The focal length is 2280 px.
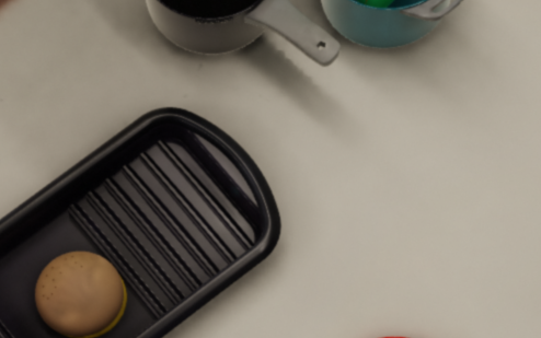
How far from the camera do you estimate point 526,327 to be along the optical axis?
1757 millimetres

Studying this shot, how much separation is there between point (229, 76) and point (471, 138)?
201 mm

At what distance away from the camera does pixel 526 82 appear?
6.014 ft

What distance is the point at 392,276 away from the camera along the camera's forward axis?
177.5 cm

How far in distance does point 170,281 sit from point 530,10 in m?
0.371

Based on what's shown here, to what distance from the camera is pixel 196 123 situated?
179.1cm

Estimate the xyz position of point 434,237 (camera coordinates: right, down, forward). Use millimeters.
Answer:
(128, 54, 1786)

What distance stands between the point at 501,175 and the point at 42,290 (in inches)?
14.64

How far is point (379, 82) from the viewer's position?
1.836 meters

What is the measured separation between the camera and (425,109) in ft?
5.991

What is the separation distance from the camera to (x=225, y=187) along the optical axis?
70.85 inches

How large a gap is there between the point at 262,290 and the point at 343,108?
0.166 m

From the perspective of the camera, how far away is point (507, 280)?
1.772m

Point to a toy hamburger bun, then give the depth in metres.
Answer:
[83,300], 1.741 metres

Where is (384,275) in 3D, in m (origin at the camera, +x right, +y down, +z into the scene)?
(0.089, 0.083, 1.775)

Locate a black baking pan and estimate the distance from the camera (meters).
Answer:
(118, 205), 1.798 meters
